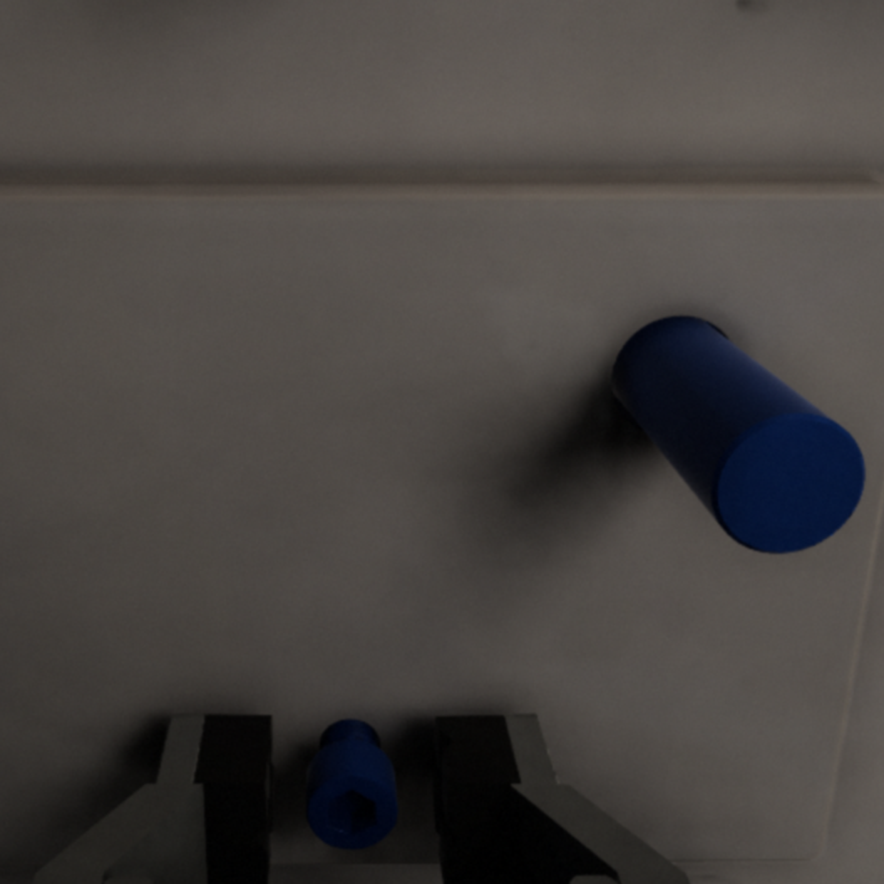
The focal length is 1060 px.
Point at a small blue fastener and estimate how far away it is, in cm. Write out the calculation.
Pixel: (342, 817)
Edge pixels: (352, 720), (352, 848)
Span in the image = 848 - 720 = 128 px
Actual span ≈ 1.8 cm
Depth = focal length × actual span / span in the image = 1060 × 1.8 / 128 = 14.9 cm
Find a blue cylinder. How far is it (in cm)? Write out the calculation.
Pixel: (807, 484)
Edge pixels: (686, 482), (785, 383)
Span in the image = √((785 - 686)² + (482 - 383)²) = 140 px
Actual span ≈ 1.5 cm
Depth = focal length × actual span / span in the image = 1060 × 1.5 / 140 = 11.4 cm
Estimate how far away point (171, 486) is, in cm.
14.6
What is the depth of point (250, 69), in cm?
14.3
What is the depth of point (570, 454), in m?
0.15
